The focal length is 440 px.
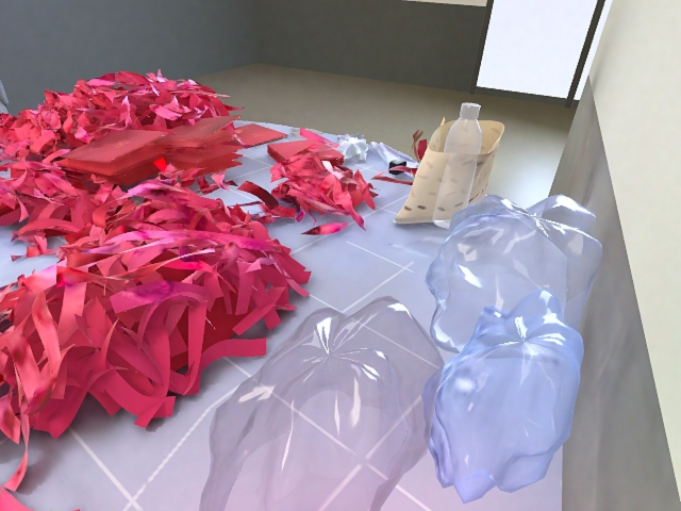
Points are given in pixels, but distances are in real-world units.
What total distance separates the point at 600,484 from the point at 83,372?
0.46 meters

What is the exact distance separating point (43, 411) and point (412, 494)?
0.36 meters

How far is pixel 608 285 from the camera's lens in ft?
1.50

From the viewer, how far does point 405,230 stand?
0.82 m

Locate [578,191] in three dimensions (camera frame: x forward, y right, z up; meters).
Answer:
(0.861, 0.463, 0.125)

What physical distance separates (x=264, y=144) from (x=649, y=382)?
1.04 m

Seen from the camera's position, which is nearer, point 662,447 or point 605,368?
point 662,447

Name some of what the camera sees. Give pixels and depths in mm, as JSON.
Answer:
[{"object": "crumpled blue plastic bag", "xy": [495, 406], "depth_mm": 381}, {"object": "beige patterned bag", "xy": [468, 145], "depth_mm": 728}, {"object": "crumpled clear plastic bag", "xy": [544, 243], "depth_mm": 511}]

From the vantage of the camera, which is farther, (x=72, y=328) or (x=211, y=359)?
(x=211, y=359)

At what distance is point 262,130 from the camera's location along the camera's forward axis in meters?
1.25

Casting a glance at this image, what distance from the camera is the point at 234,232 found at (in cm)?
60.2

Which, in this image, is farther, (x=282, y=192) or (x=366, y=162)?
(x=366, y=162)

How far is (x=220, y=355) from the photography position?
1.627 feet

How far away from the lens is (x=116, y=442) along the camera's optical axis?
16.62 inches

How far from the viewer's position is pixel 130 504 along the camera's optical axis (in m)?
0.38

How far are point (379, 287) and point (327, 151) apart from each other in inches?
20.51

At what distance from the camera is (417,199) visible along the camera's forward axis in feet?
2.62

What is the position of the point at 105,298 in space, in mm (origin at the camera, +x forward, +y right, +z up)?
(470, -249, -46)
